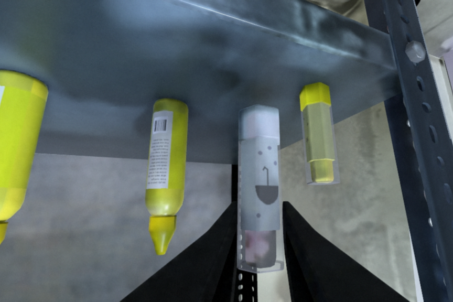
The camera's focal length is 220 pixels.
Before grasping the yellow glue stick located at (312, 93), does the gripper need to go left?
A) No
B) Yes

A

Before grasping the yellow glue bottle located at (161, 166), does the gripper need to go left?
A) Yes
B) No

A

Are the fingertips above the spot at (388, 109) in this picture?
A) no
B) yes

A

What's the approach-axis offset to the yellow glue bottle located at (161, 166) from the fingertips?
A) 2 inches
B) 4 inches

A

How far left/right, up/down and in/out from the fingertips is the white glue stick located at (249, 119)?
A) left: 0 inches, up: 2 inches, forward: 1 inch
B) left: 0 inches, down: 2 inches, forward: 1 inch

A

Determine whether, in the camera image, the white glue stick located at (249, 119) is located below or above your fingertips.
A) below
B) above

B

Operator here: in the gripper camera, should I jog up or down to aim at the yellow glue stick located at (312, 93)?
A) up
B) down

A

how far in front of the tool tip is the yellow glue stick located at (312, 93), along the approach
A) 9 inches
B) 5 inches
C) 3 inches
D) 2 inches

C

